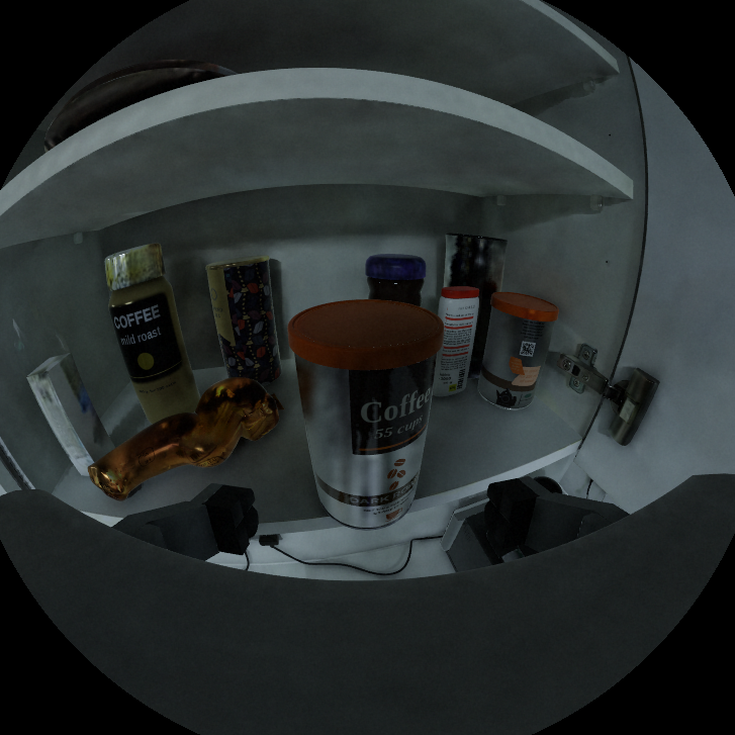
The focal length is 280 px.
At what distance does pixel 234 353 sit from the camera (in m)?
0.30

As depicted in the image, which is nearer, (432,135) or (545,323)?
(432,135)

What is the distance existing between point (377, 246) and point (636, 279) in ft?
1.00

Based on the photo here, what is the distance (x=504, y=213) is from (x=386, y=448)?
1.128 feet

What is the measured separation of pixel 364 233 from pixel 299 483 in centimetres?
30.2

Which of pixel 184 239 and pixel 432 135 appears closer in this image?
pixel 432 135

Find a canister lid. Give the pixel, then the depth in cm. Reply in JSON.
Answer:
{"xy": [347, 331], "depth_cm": 12.1}

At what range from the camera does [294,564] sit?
686 mm

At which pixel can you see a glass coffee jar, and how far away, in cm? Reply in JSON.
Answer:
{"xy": [149, 339], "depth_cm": 20.6}

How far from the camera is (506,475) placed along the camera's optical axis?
20.8 centimetres

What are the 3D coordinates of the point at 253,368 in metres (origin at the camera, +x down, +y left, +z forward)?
(0.001, 0.134, 0.309)

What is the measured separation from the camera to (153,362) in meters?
0.21

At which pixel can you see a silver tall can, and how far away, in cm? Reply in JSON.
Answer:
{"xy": [380, 417], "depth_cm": 11.8}

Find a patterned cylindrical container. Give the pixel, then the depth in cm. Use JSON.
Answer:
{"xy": [253, 326], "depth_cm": 28.9}

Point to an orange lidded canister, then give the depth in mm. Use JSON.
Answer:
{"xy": [527, 349], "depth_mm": 243}

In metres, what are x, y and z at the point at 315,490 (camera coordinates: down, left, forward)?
(0.094, 0.039, 0.196)

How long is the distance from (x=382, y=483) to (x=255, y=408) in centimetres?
14.3

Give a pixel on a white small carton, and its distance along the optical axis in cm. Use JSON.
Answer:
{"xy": [54, 400], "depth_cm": 12.5}

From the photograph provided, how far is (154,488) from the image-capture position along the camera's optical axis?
175 millimetres

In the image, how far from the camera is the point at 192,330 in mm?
337

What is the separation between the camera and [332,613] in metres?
0.03

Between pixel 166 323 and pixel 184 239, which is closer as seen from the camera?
pixel 166 323

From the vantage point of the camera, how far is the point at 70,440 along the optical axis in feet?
0.47
